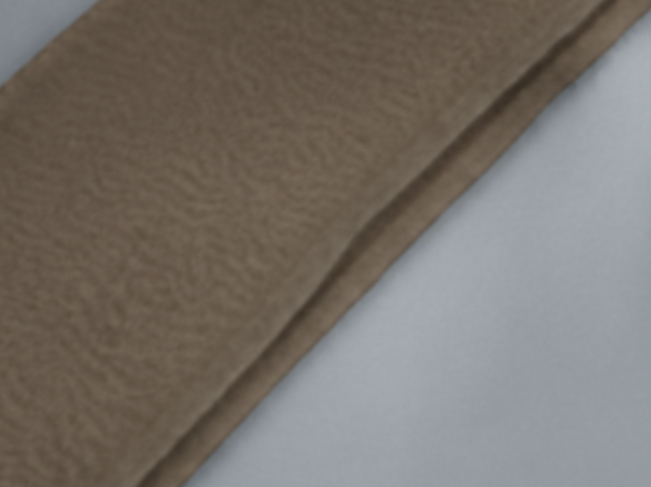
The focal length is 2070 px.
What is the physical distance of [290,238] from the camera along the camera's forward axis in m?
0.779

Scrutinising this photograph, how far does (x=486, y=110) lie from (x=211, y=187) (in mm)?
110

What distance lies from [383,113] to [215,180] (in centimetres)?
7.0

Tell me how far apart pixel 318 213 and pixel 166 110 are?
7.8 cm

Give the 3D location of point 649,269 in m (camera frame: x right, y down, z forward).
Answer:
(0.121, 0.010, 0.769)

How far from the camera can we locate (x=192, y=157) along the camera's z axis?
0.802m

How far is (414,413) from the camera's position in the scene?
0.749m

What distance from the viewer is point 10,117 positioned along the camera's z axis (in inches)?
32.03

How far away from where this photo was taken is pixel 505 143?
79.6 cm

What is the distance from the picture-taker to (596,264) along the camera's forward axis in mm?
772

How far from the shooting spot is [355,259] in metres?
0.778

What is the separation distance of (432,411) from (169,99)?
168 mm

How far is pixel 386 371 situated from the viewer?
759mm

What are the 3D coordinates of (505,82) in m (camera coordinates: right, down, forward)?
(0.070, -0.063, 0.804)

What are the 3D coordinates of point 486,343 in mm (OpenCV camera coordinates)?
(59, 37, 760)

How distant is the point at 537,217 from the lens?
30.86 inches
